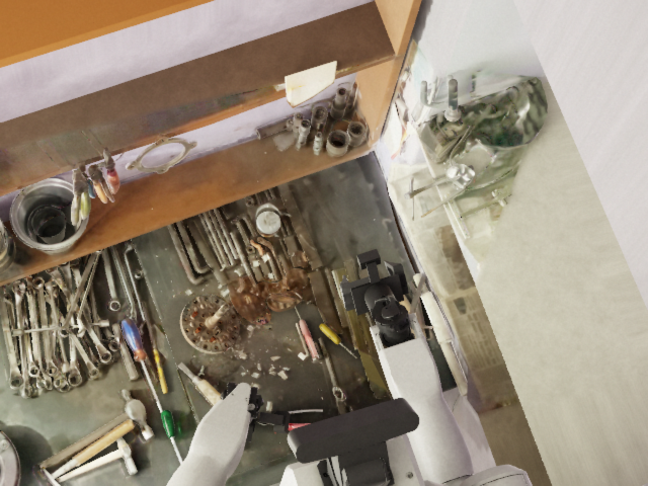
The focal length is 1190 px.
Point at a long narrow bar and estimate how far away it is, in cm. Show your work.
Pixel: (341, 309)
Opposite edges: (328, 269), (345, 326)
Span in pixels = sqrt((345 - 328)^2 + (326 - 269)^2) = 59 px
Actual span: about 14.1 cm
Depth = focal length * actual span / span in pixels = 1190 * 14.1 / 59 = 284.4 cm
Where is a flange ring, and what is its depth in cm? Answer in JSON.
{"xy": [159, 143], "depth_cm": 226.5}
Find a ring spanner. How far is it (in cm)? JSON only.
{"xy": [24, 375], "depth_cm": 252.4}
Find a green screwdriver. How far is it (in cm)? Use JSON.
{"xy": [169, 428], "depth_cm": 251.2}
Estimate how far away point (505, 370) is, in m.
2.491
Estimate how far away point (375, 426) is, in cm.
158.6
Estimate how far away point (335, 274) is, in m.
2.700
